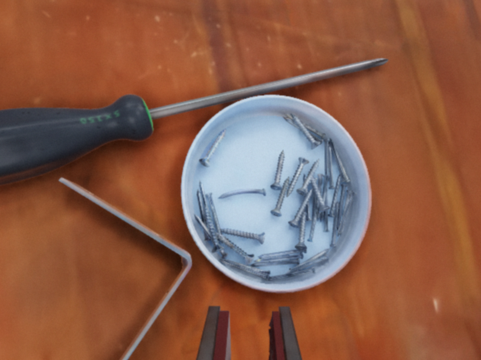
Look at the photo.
> Move the jaws to point at the silver screw seen at column 283, row 192: how far each way, in cm? Reply in plain English.
You'd go 1.8 centimeters to the right and 2.1 centimeters up.
> fingers to the screw seen at column 297, row 171 how far
I need it in cm. Reply in plain English.
Looks like 8.3 centimeters.
> Can you confirm the spot at pixel column 279, row 232 lies to the right of the end effector? Return a boolean.
True
> How far is the spot at pixel column 279, row 232 displaced vertically from the end effector's aim, in the end effector frame, in cm? Reply in plain English.
The spot at pixel column 279, row 232 is 0.2 centimeters up.
